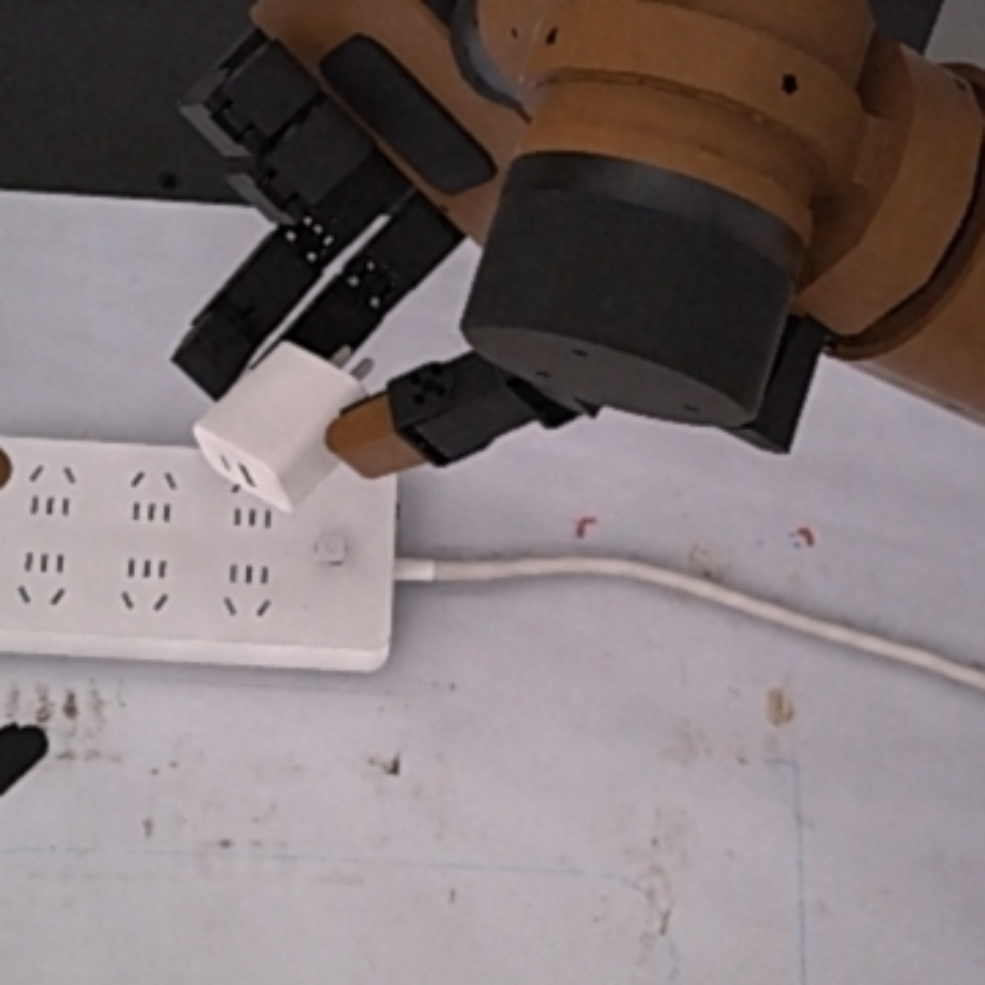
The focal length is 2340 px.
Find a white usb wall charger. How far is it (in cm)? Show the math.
Location: (269, 461)
Edges: (232, 479), (341, 370)
Size in pixels = √((341 - 232)² + (479 - 370)²) = 154 px
Actual size ≈ 5.6 cm
Distance from the camera = focal length · actual size / size in pixels = 2340 · 5.6 / 154 = 85.1 cm
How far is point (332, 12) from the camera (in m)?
0.790
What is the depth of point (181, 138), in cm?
137.2
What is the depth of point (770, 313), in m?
0.564
